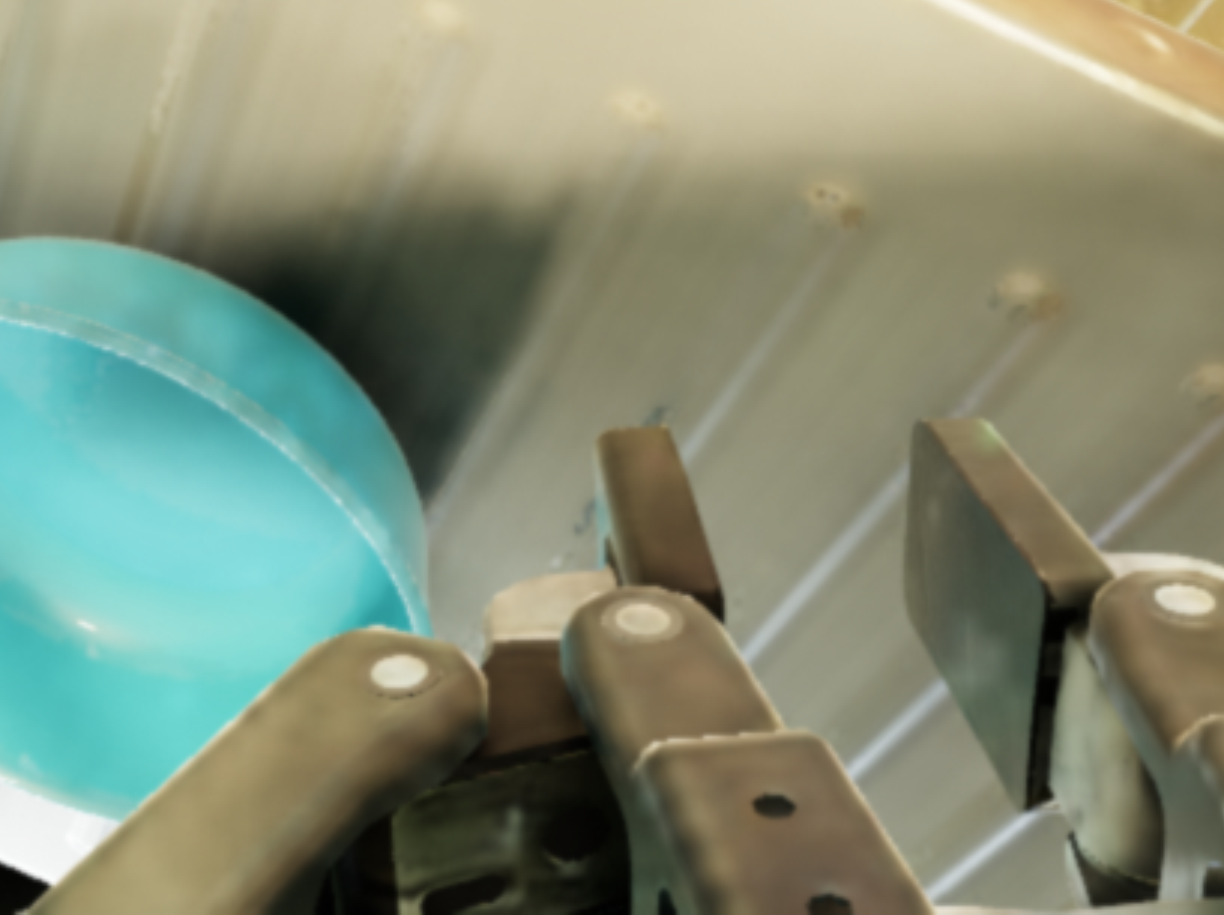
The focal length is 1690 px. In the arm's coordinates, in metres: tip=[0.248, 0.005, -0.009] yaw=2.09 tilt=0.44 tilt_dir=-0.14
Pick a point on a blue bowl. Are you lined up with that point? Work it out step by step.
Blue bowl: at (118, 494)
Going straight down, the gripper lands at: (836, 154)
Gap right in the image ≈ -0.113 m
Gap up in the image ≈ -0.081 m
Image right, in the arm's axes = (cos(yaw), sin(yaw)) = (cos(2.09), sin(2.09)) = (-0.496, 0.868)
Image up, in the arm's axes = (-sin(yaw), cos(yaw)) = (-0.868, -0.496)
Move = gap right × image right + gap up × image up = -0.113 × (-0.496, 0.868) + (-0.081) × (-0.868, -0.496) = (0.126, -0.058) m
Target = tip + move = (0.248, 0.005) + (0.126, -0.058) = (0.374, -0.053) m
Distance to move = √(0.126² + (-0.058)²) = 0.139 m
Lined up (within 0.02 m)? 0.139 ≥ 0.02, so no
